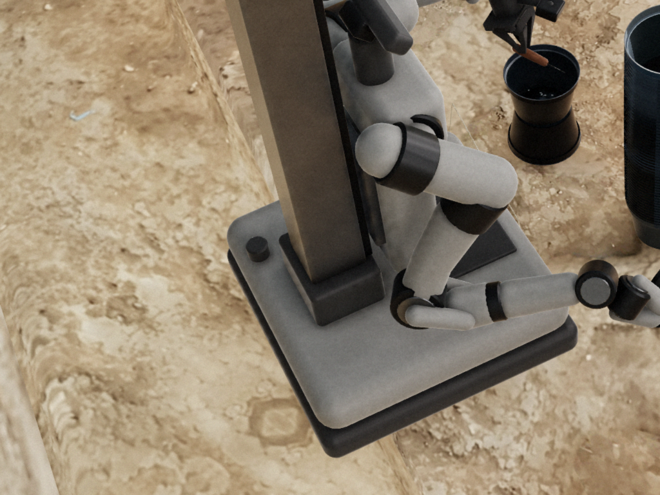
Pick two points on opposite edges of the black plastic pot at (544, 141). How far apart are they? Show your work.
Real span ≈ 14.4 cm
Edges: (507, 139), (580, 133)
Apparent span = √((580 − 507)² + (139 − 133)²) = 73 px
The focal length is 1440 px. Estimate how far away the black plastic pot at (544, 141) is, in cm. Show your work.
Depth = focal length × real span ÷ apparent span = 1440 × 14.4 ÷ 73 = 284.1 cm
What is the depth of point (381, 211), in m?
2.315
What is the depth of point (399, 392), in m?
2.398
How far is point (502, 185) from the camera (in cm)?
212.2
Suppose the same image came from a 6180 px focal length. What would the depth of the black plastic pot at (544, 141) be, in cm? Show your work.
Depth = focal length × real span ÷ apparent span = 6180 × 14.4 ÷ 73 = 1219.1 cm
